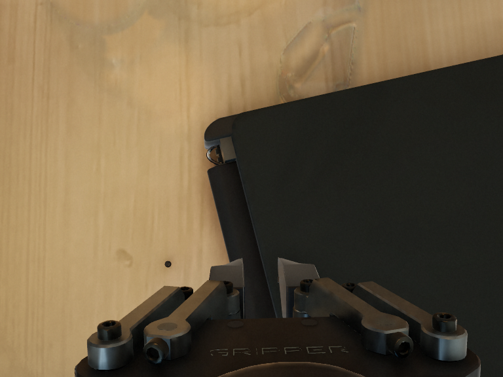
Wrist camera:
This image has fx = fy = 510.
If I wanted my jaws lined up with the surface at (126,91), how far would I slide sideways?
Best guess: 7.6cm left.
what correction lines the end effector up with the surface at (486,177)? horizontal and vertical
Move the gripper 12.7cm right and 3.4cm up.
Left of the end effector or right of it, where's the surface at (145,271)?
I'm going with left.
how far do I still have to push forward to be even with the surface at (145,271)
Estimated 5.3cm.
